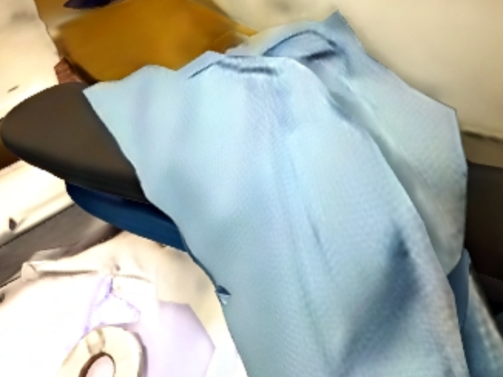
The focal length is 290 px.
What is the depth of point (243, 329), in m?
0.181
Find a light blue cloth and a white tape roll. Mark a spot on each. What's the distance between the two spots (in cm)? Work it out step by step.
Light blue cloth: pixel (292, 251), depth: about 17.2 cm
White tape roll: pixel (124, 356), depth: about 31.4 cm
Difference across the image: about 23.2 cm
Depth difference = 31.4 - 17.2 = 14.2 cm
Total distance = sqrt(difference across the image^2 + depth difference^2) = sqrt(23.2^2 + 14.2^2) = 27.2 cm
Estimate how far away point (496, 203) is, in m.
0.221
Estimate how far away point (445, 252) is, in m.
0.160
